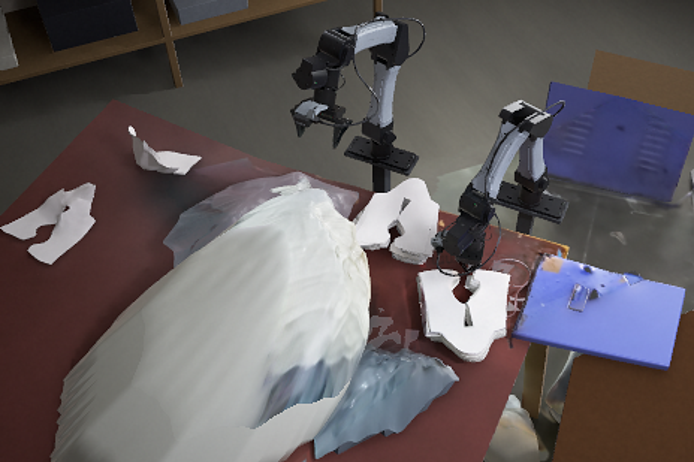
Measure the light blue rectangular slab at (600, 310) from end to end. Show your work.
Physical span ≈ 38.4 cm
Opposite edges: (526, 294), (677, 327)
Span in pixels = sqrt((677 - 526)^2 + (327 - 294)^2) = 155 px
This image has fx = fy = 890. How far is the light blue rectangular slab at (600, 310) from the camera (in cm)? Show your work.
Depth = focal length * physical span / span in pixels = 890 * 38.4 / 155 = 220.5 cm
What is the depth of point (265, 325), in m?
2.050
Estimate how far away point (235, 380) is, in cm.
199.0
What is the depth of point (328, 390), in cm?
204.6
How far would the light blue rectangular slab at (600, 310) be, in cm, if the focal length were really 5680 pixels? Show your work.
Depth = focal length * physical span / span in pixels = 5680 * 38.4 / 155 = 1407.2 cm
